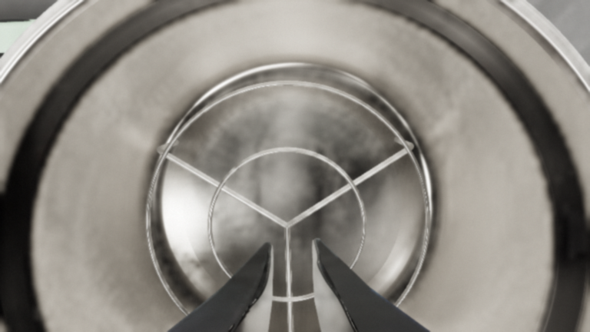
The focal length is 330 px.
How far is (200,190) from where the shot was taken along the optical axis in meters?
0.156

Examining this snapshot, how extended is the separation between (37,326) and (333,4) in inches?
4.60

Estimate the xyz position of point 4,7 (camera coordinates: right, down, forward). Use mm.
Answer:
(-174, -95, 198)

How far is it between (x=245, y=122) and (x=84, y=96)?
74mm

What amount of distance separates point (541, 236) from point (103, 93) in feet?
0.422

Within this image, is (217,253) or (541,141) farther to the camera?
(217,253)

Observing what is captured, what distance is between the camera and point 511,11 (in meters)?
0.066

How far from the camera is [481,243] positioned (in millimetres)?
124

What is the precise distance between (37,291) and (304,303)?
0.359ft

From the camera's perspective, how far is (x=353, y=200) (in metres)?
0.157

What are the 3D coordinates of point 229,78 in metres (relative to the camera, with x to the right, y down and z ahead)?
(-0.029, -0.039, 0.147)

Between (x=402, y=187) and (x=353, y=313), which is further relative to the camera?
(x=402, y=187)

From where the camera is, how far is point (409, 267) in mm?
161

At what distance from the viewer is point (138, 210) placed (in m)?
0.150

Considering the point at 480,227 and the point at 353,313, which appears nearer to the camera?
the point at 353,313

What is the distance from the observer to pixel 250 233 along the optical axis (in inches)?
6.24

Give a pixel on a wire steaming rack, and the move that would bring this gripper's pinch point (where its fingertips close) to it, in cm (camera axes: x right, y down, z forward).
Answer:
[290, 300], offset (-0.1, 2.0, 0.5)

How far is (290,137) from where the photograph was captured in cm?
15.3
